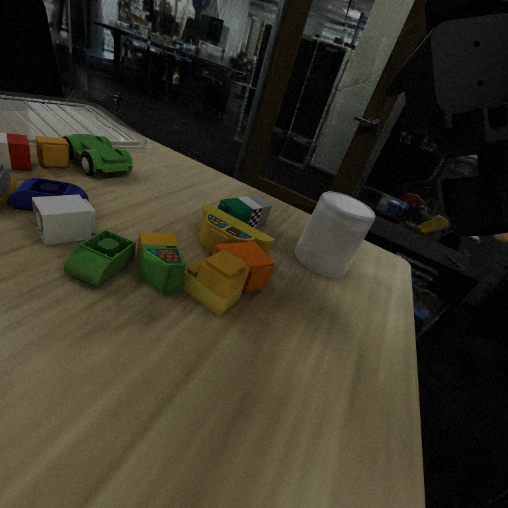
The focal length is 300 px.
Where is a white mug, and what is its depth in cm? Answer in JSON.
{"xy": [339, 240], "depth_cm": 33.5}
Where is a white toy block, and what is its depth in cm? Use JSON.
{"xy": [67, 214], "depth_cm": 26.2}
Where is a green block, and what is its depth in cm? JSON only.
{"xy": [92, 260], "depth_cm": 23.9}
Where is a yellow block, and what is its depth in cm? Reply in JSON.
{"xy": [202, 279], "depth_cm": 25.2}
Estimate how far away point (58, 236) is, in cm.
26.8
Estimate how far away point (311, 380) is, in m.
0.233
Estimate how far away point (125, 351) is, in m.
0.206
